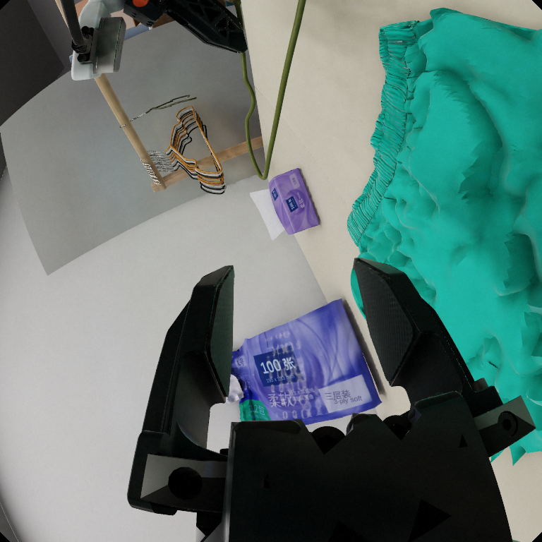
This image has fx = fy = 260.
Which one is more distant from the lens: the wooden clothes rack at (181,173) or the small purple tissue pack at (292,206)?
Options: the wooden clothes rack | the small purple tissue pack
the wooden clothes rack

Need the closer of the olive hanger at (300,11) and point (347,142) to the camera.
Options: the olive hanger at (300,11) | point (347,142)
the olive hanger at (300,11)

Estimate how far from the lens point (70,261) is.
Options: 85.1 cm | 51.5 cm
85.1 cm

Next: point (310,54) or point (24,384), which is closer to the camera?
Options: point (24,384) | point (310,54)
point (310,54)

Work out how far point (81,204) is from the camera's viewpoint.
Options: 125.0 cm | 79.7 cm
79.7 cm

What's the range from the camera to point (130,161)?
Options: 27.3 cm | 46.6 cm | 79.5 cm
79.5 cm

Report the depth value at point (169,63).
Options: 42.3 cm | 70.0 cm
70.0 cm

